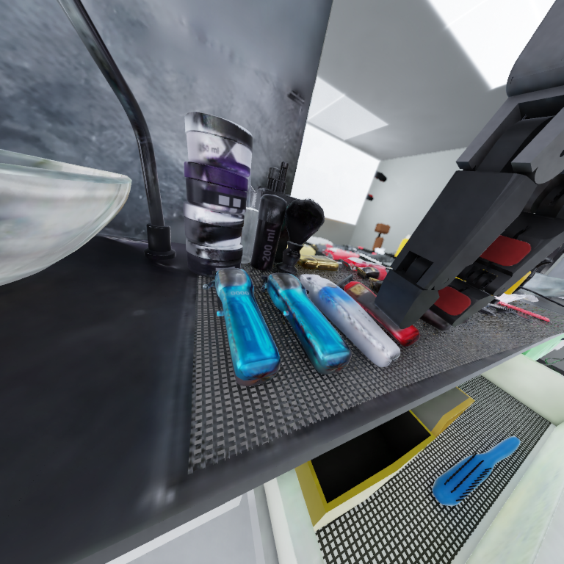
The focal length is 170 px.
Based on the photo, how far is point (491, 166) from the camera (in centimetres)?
11.8

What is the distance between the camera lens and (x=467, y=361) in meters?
0.223

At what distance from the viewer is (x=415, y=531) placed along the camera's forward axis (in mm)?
176

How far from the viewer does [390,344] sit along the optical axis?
16.8 centimetres

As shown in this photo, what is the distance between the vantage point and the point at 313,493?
0.467ft

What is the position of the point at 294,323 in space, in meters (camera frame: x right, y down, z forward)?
(0.013, 0.045, 0.182)

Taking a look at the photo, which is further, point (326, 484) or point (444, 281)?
point (326, 484)

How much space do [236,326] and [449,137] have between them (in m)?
0.812

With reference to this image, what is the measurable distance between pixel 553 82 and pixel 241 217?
0.907 ft

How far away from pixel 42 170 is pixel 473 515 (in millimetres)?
513

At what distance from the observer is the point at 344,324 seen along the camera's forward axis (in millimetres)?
203

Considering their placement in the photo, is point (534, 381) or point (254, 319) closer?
point (254, 319)

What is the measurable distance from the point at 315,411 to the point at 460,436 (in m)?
0.342

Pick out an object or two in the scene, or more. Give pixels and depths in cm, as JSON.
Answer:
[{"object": "black spray can", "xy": [262, 255], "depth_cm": 33.9}, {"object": "black neck duster", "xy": [298, 226], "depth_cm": 31.5}, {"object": "blue hair brush", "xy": [477, 471], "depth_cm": 22.4}, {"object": "blue clipper", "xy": [250, 324], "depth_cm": 14.5}]

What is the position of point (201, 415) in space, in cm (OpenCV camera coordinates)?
(-5.1, 8.4, 10.7)

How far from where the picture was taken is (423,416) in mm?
226

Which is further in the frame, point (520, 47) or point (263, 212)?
point (520, 47)

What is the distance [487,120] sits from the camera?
1.754ft
